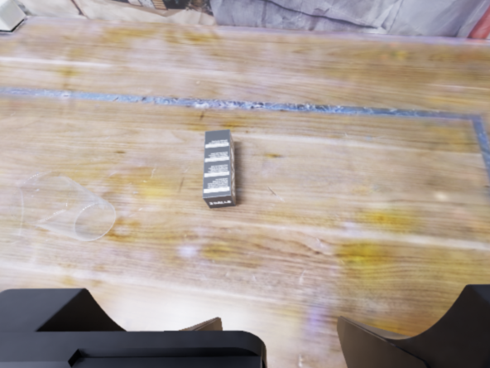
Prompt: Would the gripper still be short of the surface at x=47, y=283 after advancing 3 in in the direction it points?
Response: Yes.

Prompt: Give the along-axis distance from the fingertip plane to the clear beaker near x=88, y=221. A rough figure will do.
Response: Looks like 0.19 m.

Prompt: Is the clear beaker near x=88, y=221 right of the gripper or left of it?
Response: Confirmed: left.

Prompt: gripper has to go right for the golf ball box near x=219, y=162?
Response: No.

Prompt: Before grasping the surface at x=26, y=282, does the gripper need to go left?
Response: Yes.

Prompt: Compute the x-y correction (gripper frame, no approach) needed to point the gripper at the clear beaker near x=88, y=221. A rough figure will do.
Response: You'd move 0.27 m to the left and 0.03 m down.

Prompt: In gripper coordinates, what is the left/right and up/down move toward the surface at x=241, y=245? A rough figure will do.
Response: In the gripper's frame, pointing the fingers straight at the surface at x=241, y=245 calls for a shift of 0.06 m to the left and 0.08 m down.

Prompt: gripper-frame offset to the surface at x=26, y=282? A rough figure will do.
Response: In the end effector's own frame, reaching the surface at x=26, y=282 takes a move of 0.37 m to the left, 0.11 m down and 0.16 m forward.

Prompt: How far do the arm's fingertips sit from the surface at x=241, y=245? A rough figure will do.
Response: Distance is 0.22 m.

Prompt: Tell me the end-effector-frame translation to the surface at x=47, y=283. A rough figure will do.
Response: Using the gripper's own axes, the move from the fingertips to the surface at x=47, y=283 is 0.34 m to the left, 0.12 m down and 0.16 m forward.

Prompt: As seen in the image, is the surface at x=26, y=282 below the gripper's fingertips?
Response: No.

